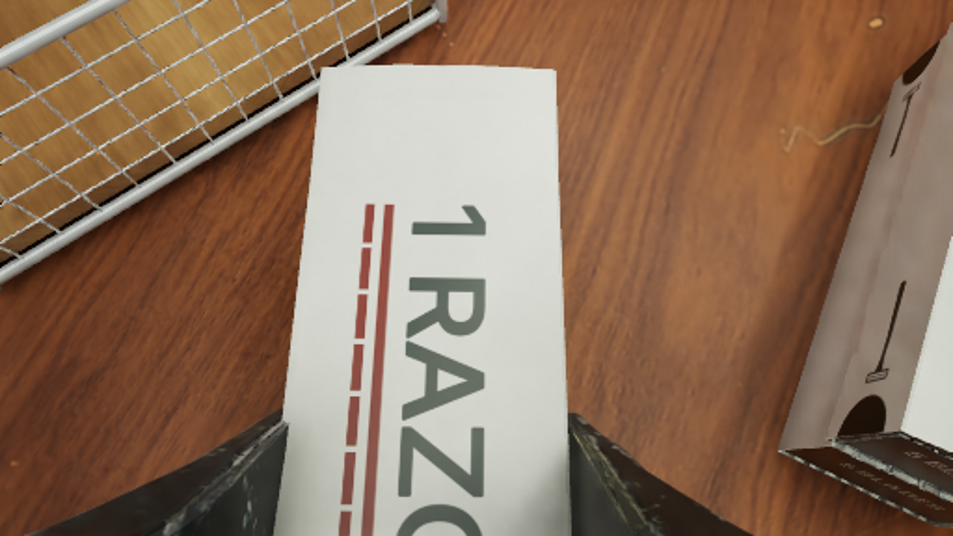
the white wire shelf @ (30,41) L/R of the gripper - Left
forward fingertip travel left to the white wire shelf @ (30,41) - 7.7 cm
